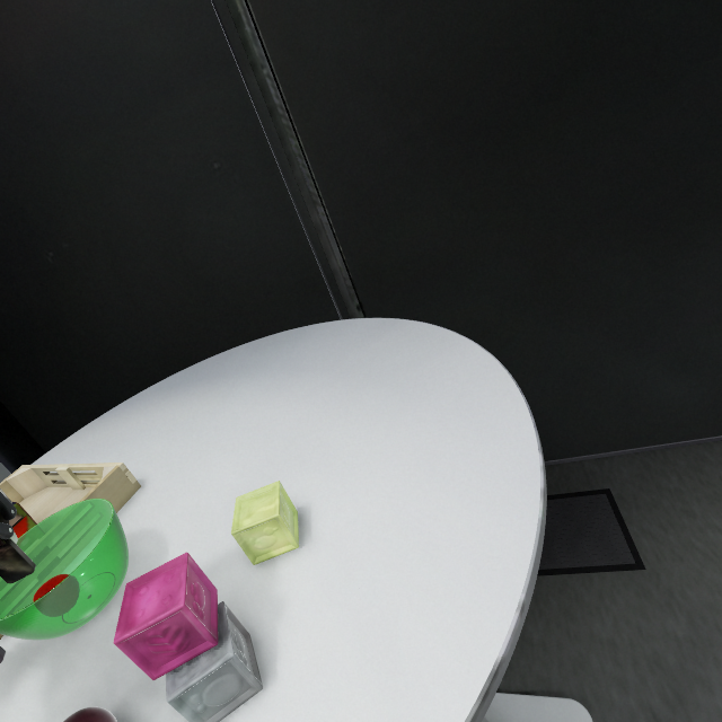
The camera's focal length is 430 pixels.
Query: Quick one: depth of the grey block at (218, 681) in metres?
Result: About 0.329 m.
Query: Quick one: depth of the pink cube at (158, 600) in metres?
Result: About 0.328 m.
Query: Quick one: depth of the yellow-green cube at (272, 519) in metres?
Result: About 0.440 m.
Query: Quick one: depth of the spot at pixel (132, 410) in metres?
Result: About 0.970 m.
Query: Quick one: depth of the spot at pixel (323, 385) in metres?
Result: About 0.764 m.
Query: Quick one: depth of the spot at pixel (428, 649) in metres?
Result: About 0.334 m.
